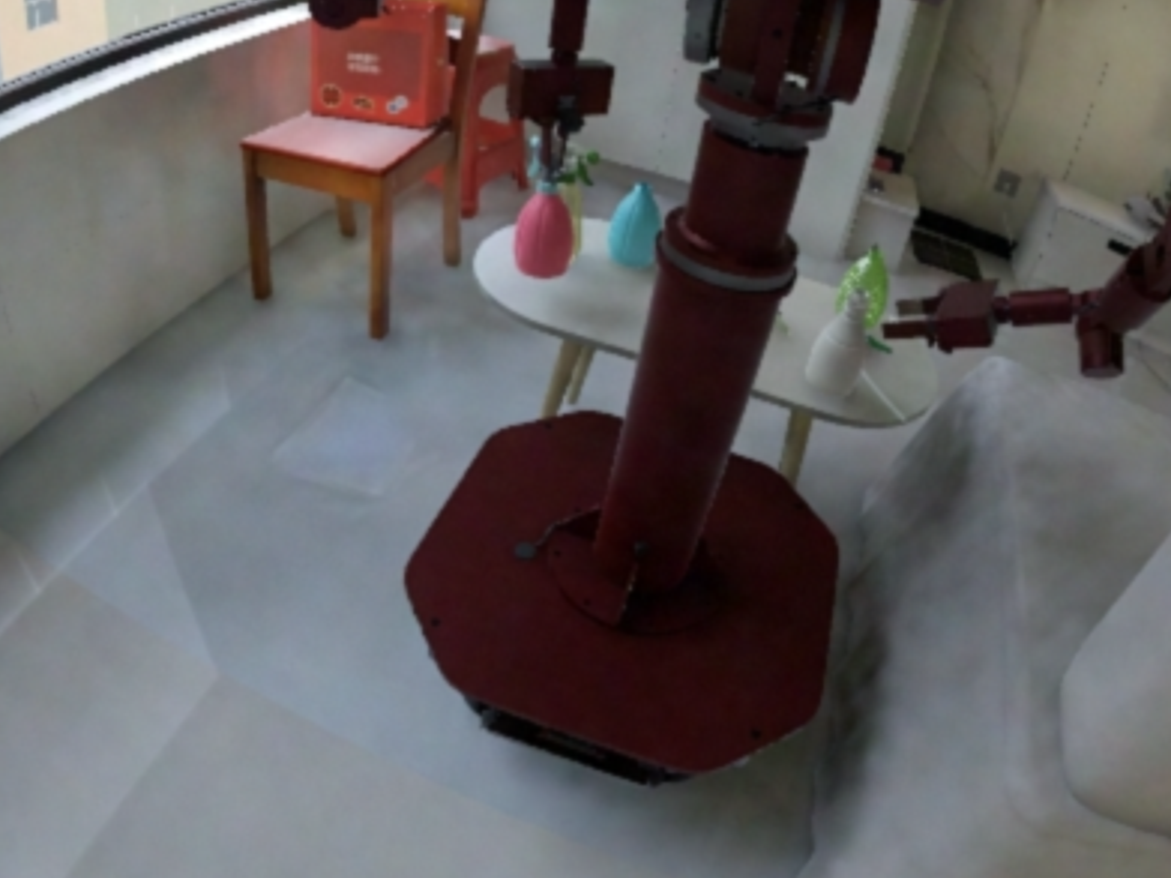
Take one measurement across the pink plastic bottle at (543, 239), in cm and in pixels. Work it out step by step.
True size ≈ 12.4 cm
Edges: (543, 195), (543, 278)
Size in pixels = 278 - 195 = 83 px
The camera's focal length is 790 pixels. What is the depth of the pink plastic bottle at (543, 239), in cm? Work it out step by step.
Depth = focal length * true size / size in pixels = 790 * 12.4 / 83 = 118.0 cm
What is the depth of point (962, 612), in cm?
91.0
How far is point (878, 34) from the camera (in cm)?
188.6
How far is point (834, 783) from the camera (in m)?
0.99
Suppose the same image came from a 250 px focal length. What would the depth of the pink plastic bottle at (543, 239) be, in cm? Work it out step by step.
Depth = focal length * true size / size in pixels = 250 * 12.4 / 83 = 37.3 cm
